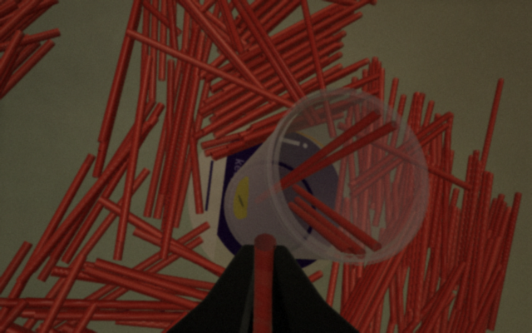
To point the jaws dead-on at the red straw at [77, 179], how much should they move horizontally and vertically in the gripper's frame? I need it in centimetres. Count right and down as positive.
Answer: -12, 7
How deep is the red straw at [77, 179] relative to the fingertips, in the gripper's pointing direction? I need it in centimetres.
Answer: 16
